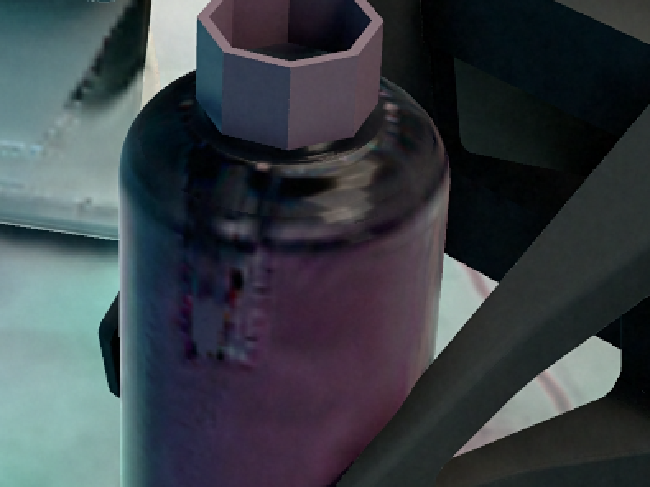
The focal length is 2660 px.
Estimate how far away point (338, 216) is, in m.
0.336
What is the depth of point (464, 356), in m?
0.359
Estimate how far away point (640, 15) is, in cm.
38.3
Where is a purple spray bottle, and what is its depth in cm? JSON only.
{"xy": [265, 249], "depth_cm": 33.6}
